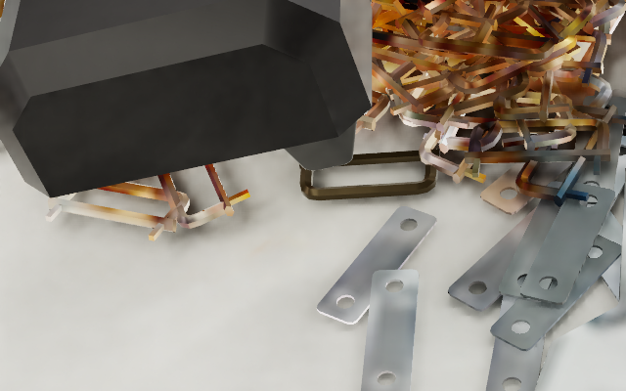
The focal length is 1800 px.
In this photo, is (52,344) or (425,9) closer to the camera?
(52,344)

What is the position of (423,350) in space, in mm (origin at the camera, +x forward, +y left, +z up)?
(390, -24, -34)

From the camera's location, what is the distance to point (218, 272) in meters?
0.416

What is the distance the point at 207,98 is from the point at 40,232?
0.158 meters

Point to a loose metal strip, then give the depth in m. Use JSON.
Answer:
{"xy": [396, 356], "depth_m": 0.388}

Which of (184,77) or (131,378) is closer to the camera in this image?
(184,77)

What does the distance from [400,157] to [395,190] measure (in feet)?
0.037

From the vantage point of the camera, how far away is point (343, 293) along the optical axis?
40.3 centimetres

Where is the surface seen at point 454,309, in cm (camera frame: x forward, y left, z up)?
(39.8, -3.1, -2.5)

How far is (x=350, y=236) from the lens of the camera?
41.9cm

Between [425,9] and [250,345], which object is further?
[425,9]

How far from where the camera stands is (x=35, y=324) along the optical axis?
41.2 centimetres

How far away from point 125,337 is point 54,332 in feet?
0.057

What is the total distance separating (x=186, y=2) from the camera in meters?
0.283

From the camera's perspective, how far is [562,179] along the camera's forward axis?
1.386 feet

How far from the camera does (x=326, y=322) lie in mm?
400

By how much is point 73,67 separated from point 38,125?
0.041 ft

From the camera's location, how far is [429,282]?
405mm
